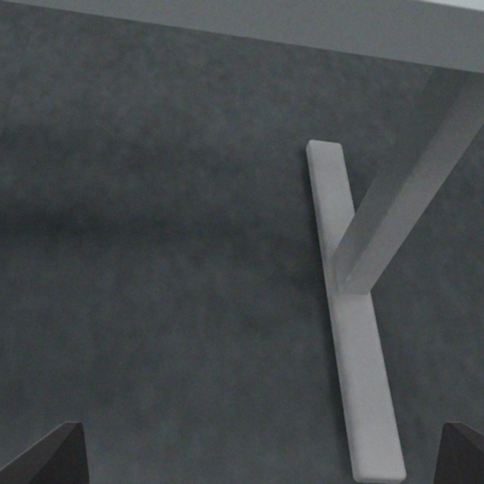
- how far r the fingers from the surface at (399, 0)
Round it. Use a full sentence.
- Measured from the fingertips, the surface at (399, 0) is 17 centimeters away.
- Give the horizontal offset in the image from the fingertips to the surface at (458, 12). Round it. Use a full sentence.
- The side-to-side move that centers the gripper on the surface at (458, 12) is 7 centimeters right.
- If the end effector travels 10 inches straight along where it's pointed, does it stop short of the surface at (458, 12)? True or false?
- false
